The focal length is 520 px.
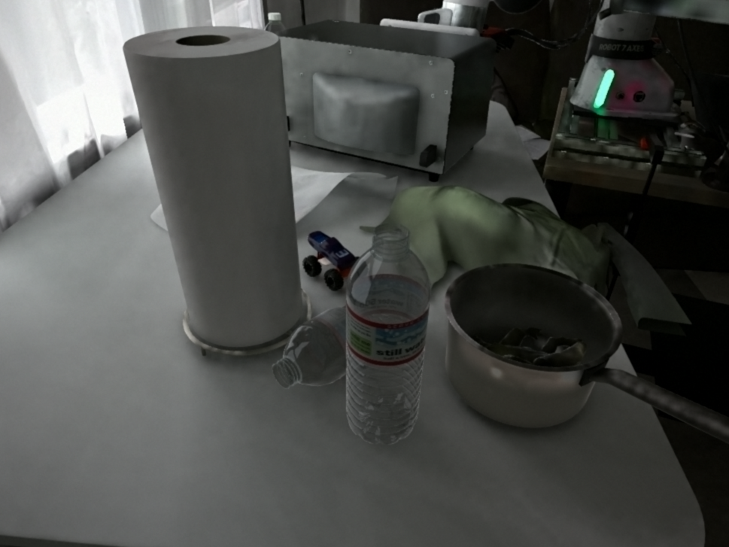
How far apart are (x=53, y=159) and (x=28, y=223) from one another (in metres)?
0.153

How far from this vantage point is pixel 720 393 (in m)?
1.208

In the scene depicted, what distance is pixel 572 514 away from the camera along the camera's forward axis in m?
0.392

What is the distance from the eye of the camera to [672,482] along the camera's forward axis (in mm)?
416

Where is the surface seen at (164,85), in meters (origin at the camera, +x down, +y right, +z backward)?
(-0.135, -0.144, -0.373)

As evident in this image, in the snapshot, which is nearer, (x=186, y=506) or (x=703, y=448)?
(x=186, y=506)

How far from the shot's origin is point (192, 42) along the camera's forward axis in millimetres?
424

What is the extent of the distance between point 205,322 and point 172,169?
16.1 cm

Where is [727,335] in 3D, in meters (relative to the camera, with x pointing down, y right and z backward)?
(0.165, 0.973, -1.382)

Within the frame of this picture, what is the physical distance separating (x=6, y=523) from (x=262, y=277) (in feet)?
0.870

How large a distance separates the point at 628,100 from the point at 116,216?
3.294 feet

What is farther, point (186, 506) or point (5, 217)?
point (5, 217)

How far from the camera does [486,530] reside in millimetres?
380

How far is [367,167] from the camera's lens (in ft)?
3.095

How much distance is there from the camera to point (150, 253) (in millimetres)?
688

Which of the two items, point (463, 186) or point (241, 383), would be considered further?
point (463, 186)

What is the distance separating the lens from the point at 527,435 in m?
0.453
